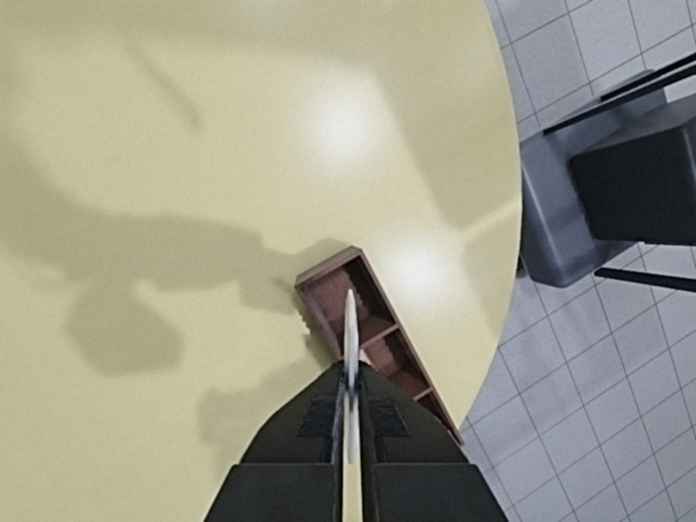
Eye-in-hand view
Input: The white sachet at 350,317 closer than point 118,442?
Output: Yes.
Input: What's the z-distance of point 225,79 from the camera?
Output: Looks like 22.6 centimetres.
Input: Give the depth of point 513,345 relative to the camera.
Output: Roughly 119.2 centimetres.
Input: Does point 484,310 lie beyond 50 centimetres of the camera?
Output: No.
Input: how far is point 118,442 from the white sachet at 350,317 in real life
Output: Straight line: 32.1 centimetres.
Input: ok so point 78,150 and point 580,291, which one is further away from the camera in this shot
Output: Point 580,291 is more distant.
